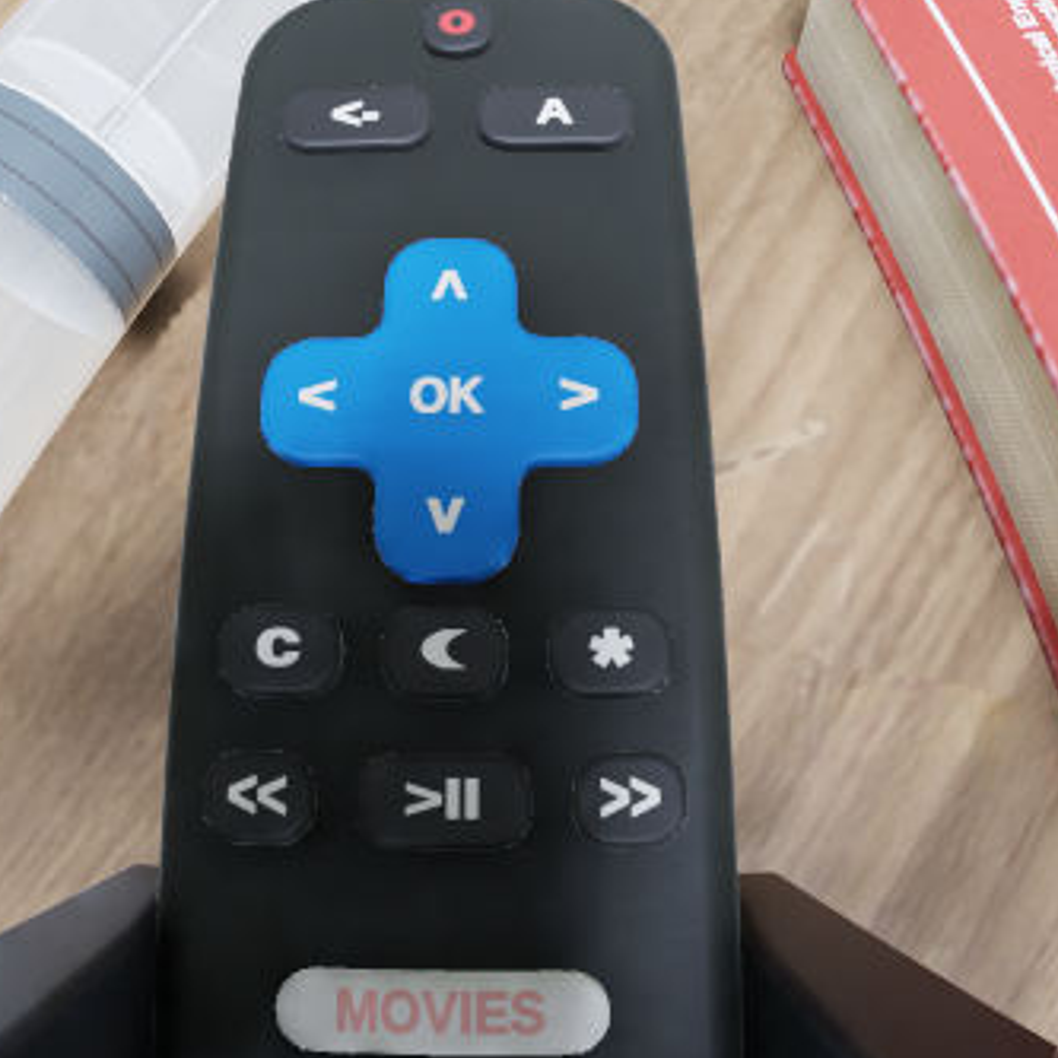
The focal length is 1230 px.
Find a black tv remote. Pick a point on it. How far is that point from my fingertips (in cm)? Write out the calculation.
Where the fingertips would meet: pixel (425, 938), depth ≈ 8.8 cm
Black tv remote: pixel (360, 1018), depth ≈ 7.2 cm
Ahead = object depth - fingertip depth = 7.2 - 8.8 = -1.6 cm
Right of the fingertips ≈ -0.3 cm
Down from the fingertips ≈ -0.1 cm
Total distance = √(ahead² + right² + down²) = √((-1.6)² + (-0.3)² + (-0.1)²) = 1.6 cm
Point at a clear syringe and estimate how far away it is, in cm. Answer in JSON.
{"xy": [4, 268], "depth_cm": 16.0}
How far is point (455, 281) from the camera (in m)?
0.096
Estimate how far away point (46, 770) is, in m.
0.172
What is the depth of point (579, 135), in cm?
10.2
